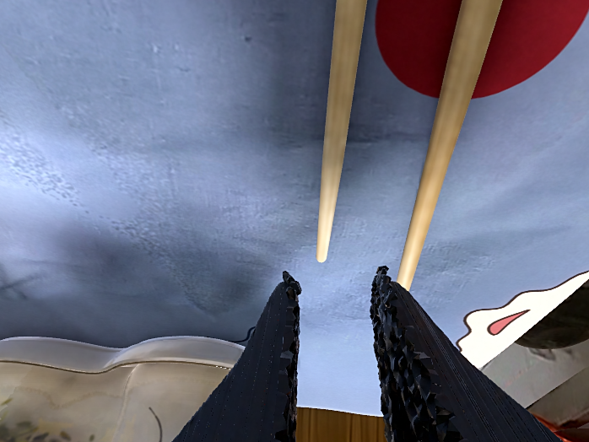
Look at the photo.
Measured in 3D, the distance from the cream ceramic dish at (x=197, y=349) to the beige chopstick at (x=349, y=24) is 6.6 in.
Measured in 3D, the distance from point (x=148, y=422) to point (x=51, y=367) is 2.5 in.
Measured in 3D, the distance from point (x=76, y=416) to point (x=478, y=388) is 8.0 in.
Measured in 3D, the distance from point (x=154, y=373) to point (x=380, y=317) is 5.9 in.
